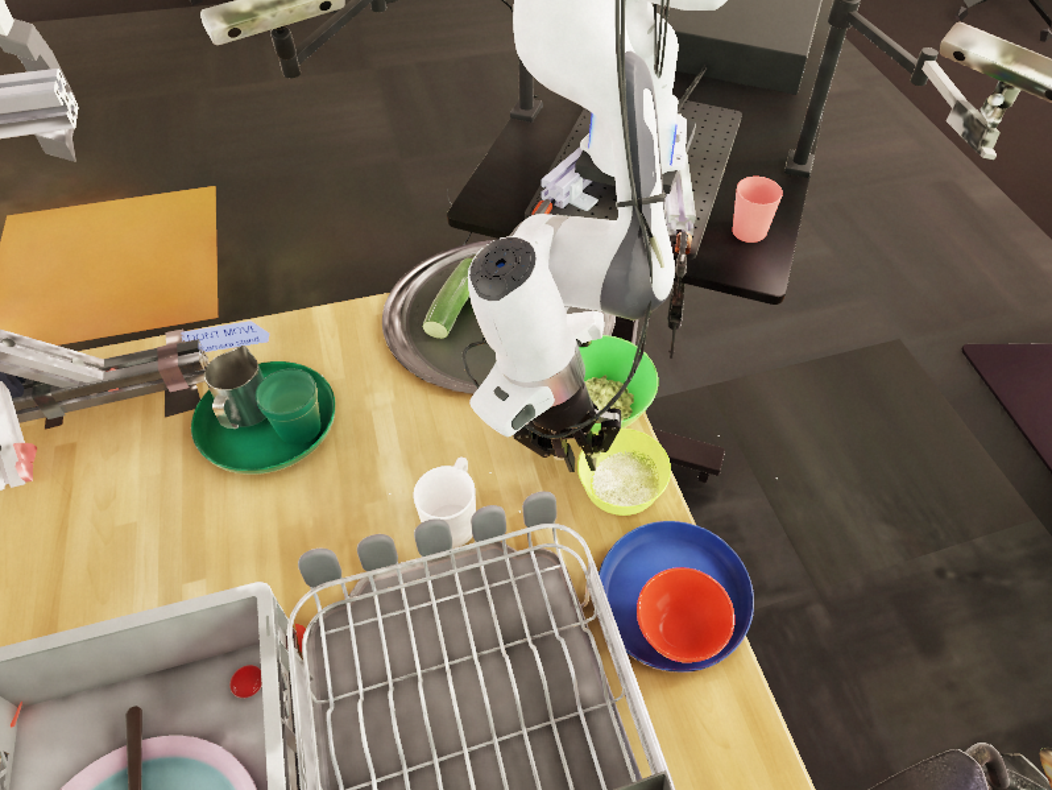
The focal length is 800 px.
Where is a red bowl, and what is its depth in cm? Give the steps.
Position in the image: (666, 608)
Edge pixels: (636, 614), (733, 614)
Apparent span = 733 - 636 = 97 px
Physical span ~ 10.9 cm
Depth = focal length * physical span / apparent span = 800 * 10.9 / 97 = 89.9 cm
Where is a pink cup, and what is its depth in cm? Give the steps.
Position in the image: (758, 211)
Edge pixels: (753, 242), (760, 176)
Apparent span = sqrt((760 - 753)**2 + (242 - 176)**2) = 66 px
Physical span ~ 11.0 cm
Depth = focal length * physical span / apparent span = 800 * 11.0 / 66 = 133.3 cm
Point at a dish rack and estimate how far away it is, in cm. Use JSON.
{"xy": [543, 513], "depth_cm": 90.3}
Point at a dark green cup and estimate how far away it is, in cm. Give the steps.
Position in the image: (284, 395)
Edge pixels: (284, 369), (291, 444)
Apparent span = sqrt((291 - 284)**2 + (444 - 369)**2) = 75 px
Physical span ~ 10.0 cm
Depth = focal length * physical span / apparent span = 800 * 10.0 / 75 = 106.7 cm
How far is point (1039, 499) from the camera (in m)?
1.967
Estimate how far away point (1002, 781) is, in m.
1.048
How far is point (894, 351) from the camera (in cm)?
226.3
